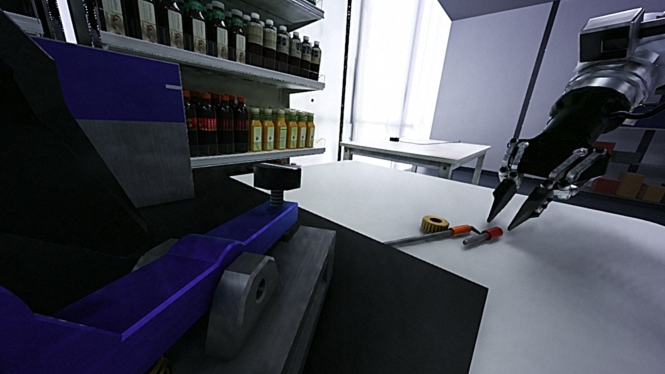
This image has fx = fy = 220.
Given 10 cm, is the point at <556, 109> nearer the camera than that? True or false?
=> false
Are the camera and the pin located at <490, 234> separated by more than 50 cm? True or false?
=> false
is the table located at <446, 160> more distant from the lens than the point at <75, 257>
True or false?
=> true
